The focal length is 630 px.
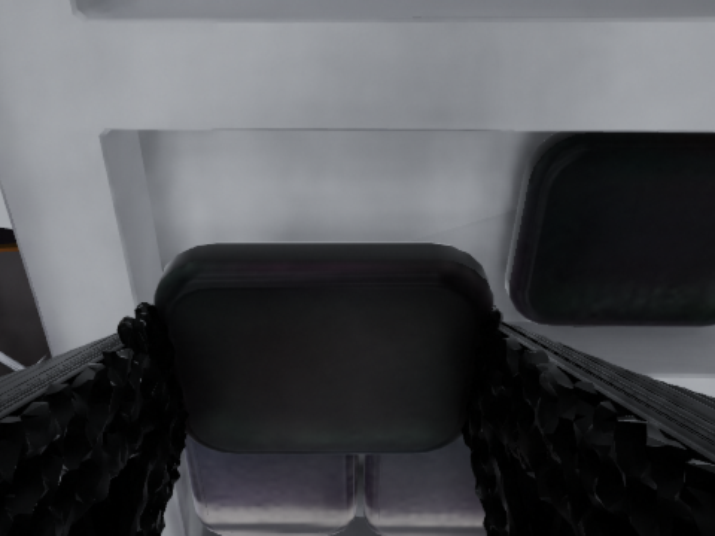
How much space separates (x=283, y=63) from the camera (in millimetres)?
88

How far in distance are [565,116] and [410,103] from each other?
0.02 metres

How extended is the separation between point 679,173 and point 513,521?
0.213 ft

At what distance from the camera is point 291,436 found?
9.7 centimetres

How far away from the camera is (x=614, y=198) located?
107 millimetres

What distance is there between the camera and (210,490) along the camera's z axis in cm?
14.2

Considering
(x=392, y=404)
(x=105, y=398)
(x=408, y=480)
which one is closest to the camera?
(x=105, y=398)

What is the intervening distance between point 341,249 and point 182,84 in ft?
0.11

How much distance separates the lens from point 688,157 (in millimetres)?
104

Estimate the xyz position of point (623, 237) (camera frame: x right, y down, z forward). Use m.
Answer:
(0.046, -0.005, 0.111)

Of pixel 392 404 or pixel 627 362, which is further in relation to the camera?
pixel 627 362

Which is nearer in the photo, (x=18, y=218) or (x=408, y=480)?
(x=18, y=218)

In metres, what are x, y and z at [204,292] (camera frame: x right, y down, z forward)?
(-0.019, 0.003, 0.079)

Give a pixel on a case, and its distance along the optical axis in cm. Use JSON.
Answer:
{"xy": [309, 331], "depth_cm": 8.4}

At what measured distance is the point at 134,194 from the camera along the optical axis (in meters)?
0.11

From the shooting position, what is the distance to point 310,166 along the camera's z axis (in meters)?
0.11

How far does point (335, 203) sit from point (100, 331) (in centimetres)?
4.8

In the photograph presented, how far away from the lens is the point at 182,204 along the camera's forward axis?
0.12m
